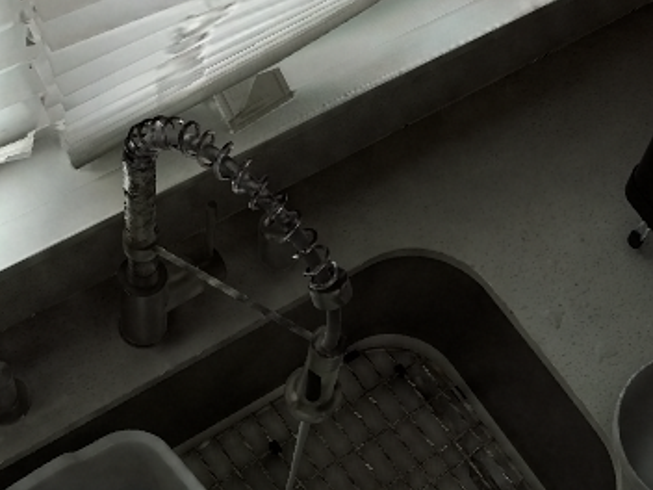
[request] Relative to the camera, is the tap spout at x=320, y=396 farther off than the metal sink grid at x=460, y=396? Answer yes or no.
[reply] no
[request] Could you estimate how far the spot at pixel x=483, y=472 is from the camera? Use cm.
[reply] 161 centimetres
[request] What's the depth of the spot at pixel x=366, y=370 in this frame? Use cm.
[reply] 166 centimetres
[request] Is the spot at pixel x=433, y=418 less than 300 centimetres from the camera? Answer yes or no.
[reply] yes
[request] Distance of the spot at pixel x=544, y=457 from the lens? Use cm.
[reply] 156 centimetres
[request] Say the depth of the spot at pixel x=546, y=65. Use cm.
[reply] 163 centimetres
